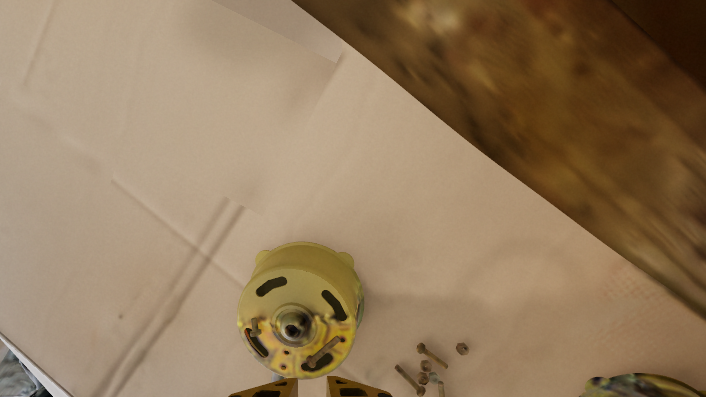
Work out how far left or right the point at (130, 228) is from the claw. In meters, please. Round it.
Probably 0.14 meters left.
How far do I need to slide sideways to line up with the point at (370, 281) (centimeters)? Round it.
Roughly 4 centimeters right.
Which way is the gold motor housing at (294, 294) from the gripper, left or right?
From what I can see, left.
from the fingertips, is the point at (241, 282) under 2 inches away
No.
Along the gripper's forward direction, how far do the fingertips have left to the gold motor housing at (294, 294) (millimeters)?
The gold motor housing at (294, 294): 26 millimeters.
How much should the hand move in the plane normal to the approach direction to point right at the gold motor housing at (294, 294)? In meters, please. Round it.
Go 0.01 meters left and 0.04 meters up.
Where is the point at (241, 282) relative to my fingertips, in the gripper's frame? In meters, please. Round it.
You'd move 0.05 meters left, 0.03 meters up and 0.07 meters forward.
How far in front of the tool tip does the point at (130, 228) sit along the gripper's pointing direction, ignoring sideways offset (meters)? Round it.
The point at (130, 228) is 0.08 meters ahead.
